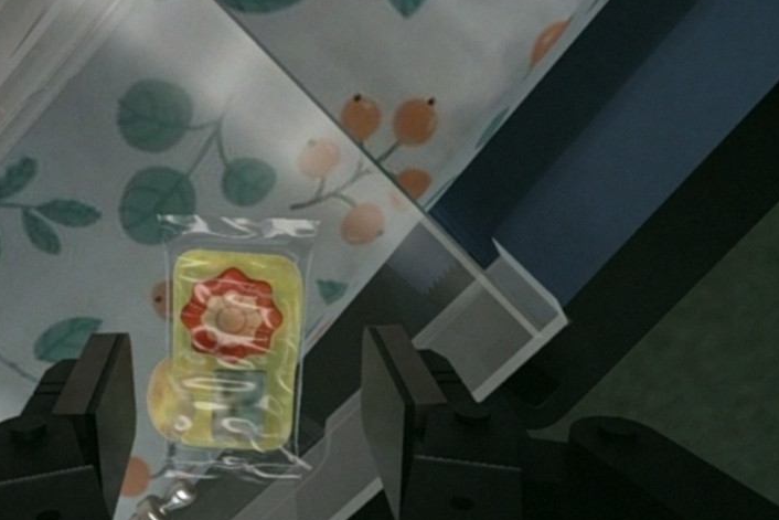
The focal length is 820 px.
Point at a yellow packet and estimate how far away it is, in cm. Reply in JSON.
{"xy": [231, 282], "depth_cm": 19.1}
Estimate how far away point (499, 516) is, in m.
0.083
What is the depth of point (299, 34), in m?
0.319
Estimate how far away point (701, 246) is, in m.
1.019
